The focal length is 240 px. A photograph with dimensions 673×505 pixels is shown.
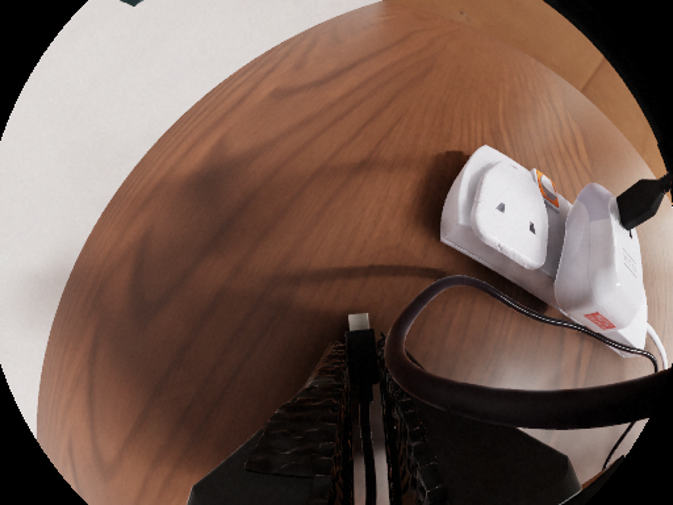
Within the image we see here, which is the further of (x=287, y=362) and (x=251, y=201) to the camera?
(x=251, y=201)

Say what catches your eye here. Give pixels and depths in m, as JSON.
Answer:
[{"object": "black charger cable", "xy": [427, 389], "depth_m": 0.027}, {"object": "white socket cover", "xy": [522, 221], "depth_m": 0.083}, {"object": "white charger", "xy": [598, 291], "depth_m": 0.051}, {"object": "charger plug", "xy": [363, 359], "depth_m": 0.088}]

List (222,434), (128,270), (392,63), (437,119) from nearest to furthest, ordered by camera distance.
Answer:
(222,434)
(128,270)
(437,119)
(392,63)

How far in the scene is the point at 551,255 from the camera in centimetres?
8.4

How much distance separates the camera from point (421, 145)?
133mm

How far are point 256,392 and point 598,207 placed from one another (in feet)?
0.562

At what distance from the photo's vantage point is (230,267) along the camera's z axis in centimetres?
10.8

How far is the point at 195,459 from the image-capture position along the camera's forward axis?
0.246ft

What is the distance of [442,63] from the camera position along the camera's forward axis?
0.175 m

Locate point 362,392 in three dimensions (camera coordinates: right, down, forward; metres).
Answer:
(0.010, 0.054, 0.083)

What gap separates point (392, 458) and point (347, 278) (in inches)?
2.92

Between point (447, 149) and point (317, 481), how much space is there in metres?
0.163

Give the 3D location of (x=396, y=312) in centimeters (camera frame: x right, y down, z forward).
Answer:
(2.6, 2.6, 10.1)

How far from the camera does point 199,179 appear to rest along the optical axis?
12.5 centimetres

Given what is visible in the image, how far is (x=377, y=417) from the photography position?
8.6 cm

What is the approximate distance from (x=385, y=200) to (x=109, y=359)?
0.601ft

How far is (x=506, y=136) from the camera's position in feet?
0.464

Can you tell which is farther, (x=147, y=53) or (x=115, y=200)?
(x=115, y=200)
